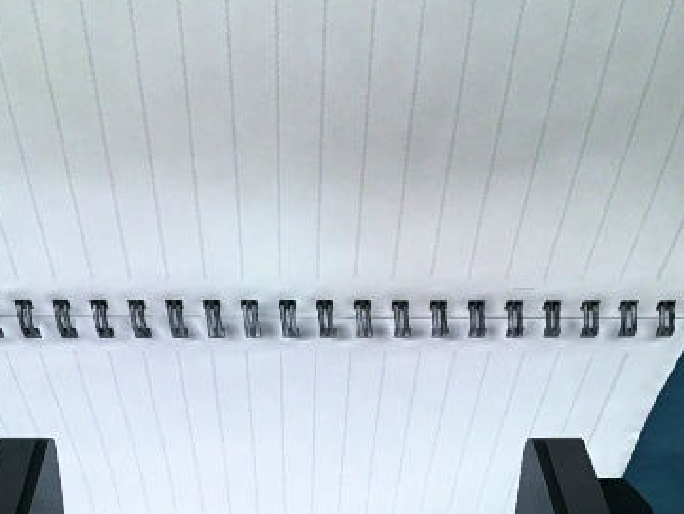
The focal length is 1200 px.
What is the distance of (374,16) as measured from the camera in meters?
0.20

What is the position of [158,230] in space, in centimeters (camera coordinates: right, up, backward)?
(-3.7, 0.5, -24.0)

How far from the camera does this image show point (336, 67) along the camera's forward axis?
8.13 inches

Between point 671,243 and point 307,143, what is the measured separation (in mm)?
80

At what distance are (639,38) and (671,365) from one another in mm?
107

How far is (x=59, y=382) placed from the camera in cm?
28.6

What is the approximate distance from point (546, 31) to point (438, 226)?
53 millimetres

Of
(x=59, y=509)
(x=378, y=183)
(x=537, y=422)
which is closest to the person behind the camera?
(x=59, y=509)

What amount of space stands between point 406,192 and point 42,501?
0.11m

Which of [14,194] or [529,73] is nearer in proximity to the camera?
[529,73]

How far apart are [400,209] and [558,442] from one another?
0.09 m

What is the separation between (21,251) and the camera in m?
0.24

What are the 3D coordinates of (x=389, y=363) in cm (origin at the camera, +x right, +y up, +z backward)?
(1.1, -2.5, -28.2)

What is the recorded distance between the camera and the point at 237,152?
0.22m

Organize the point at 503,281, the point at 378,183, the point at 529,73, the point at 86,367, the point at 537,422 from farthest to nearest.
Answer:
the point at 537,422 → the point at 86,367 → the point at 503,281 → the point at 378,183 → the point at 529,73

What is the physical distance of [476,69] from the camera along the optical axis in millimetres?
207

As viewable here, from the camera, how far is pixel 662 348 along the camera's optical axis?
279 mm

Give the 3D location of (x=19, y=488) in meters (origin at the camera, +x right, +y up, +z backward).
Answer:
(-0.039, -0.028, -0.144)

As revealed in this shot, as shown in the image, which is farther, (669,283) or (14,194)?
(669,283)

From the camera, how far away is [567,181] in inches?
9.08

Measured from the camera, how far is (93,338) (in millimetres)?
271

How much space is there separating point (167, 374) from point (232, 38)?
0.353 ft

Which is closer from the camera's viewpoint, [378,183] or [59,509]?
[59,509]
